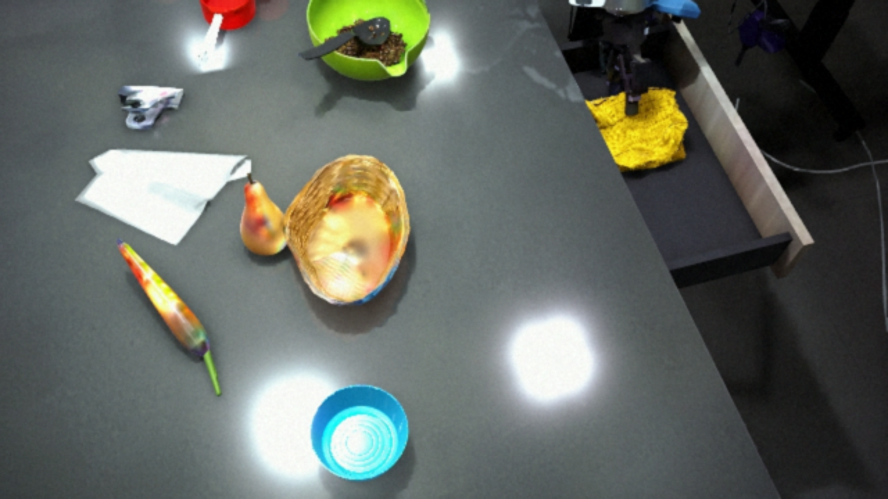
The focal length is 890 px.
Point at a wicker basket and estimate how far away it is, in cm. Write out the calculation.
Location: (346, 255)
Edge pixels: (294, 259), (404, 203)
Apparent span = sqrt((404 - 294)^2 + (259 - 203)^2) = 123 px
Physical span ≈ 17.1 cm
Depth = focal length * physical span / apparent span = 890 * 17.1 / 123 = 123.7 cm
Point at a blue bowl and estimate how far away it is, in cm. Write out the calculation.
Location: (344, 445)
Edge pixels: (309, 433), (407, 433)
Apparent span = 407 - 309 = 98 px
Physical span ≈ 11.7 cm
Depth = focal length * physical span / apparent span = 890 * 11.7 / 98 = 106.3 cm
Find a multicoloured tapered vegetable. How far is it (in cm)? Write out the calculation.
Location: (188, 338)
Edge pixels: (127, 244), (216, 370)
Apparent span = sqrt((216 - 127)^2 + (370 - 244)^2) = 154 px
Physical span ≈ 20.2 cm
Depth = focal length * physical span / apparent span = 890 * 20.2 / 154 = 116.7 cm
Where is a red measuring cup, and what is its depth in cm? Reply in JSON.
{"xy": [221, 11], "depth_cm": 139.2}
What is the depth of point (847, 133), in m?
2.547
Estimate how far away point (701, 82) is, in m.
1.522
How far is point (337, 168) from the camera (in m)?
1.252
